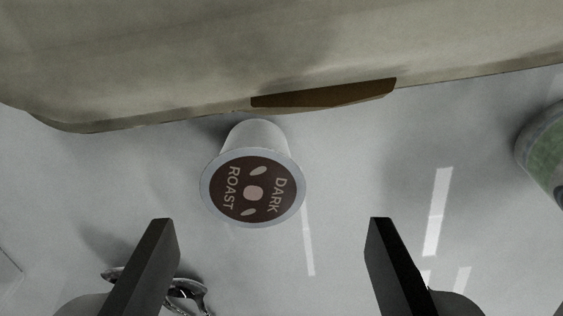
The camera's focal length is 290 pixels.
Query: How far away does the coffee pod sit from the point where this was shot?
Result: approximately 5.5 inches
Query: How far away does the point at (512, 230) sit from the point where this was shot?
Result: approximately 8.9 inches
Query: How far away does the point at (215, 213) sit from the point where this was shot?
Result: approximately 5.8 inches
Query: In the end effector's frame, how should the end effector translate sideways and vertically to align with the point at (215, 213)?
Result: 1.2 inches left / 0.8 inches down
